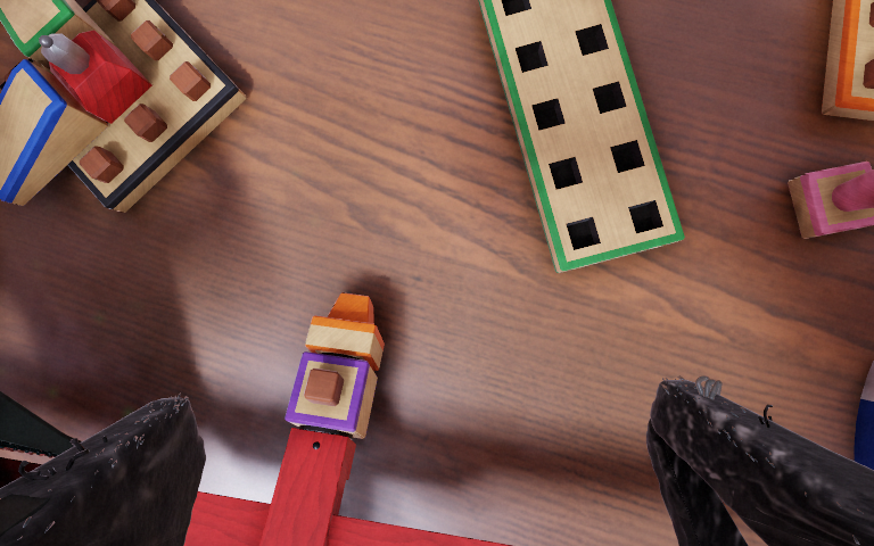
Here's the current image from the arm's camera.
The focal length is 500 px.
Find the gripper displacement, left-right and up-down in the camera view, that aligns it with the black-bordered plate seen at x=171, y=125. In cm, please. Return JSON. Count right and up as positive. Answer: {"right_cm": -13.3, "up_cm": 1.2}
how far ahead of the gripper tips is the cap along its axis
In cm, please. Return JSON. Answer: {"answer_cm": 12.1}
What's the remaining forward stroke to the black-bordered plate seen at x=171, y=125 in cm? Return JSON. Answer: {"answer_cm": 20.7}
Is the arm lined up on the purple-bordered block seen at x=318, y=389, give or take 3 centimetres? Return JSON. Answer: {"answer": false}
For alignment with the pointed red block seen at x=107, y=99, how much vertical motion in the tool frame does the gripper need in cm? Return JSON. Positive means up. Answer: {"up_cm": 2.7}
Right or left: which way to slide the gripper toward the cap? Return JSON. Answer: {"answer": "left"}
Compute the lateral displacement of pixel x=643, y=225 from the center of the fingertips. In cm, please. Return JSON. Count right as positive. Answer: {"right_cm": 11.6}
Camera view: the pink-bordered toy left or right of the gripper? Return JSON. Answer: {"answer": "right"}
